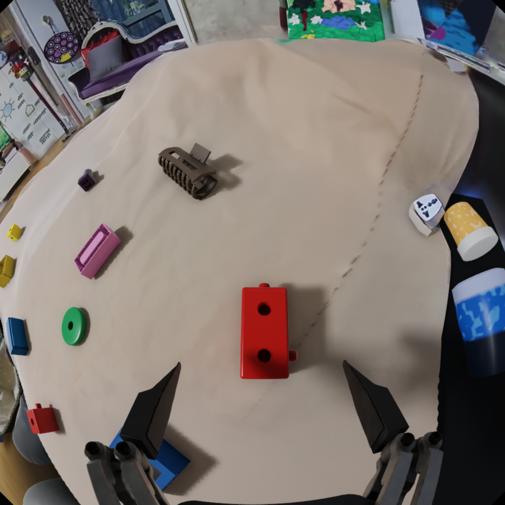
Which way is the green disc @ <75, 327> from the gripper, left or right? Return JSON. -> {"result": "left"}
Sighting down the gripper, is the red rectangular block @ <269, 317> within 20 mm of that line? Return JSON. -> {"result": true}
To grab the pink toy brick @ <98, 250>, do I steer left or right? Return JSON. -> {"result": "left"}
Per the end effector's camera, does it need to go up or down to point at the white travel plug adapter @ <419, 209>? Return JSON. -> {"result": "up"}
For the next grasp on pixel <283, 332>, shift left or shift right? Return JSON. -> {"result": "right"}
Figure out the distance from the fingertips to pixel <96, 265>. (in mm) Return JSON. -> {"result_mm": 231}
